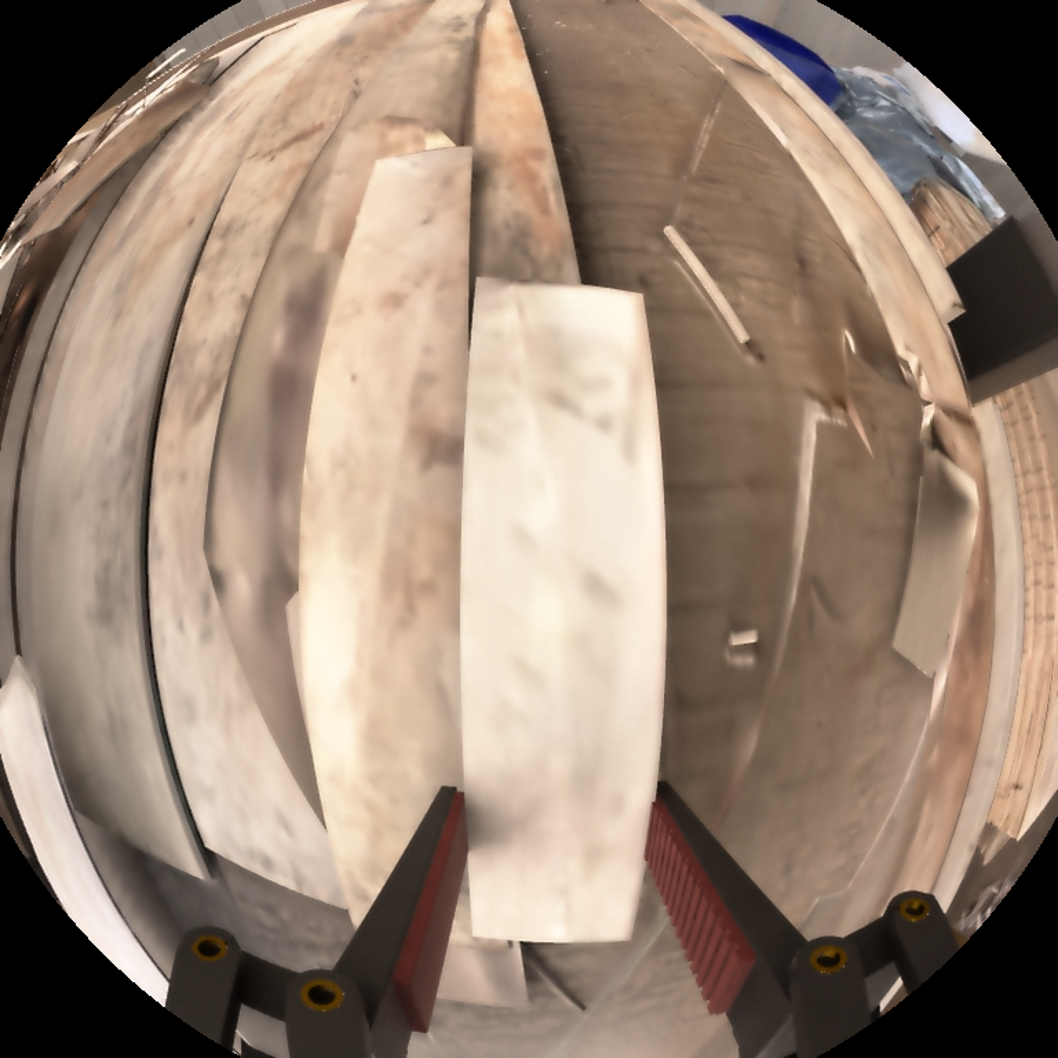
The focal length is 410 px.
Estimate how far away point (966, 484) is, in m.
0.126
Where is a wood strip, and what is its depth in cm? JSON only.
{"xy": [372, 148], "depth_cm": 14.5}
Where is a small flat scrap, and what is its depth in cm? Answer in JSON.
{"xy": [937, 598], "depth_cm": 12.7}
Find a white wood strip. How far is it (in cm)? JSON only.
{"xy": [561, 612], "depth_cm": 9.8}
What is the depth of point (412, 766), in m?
0.116
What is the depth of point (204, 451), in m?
0.137
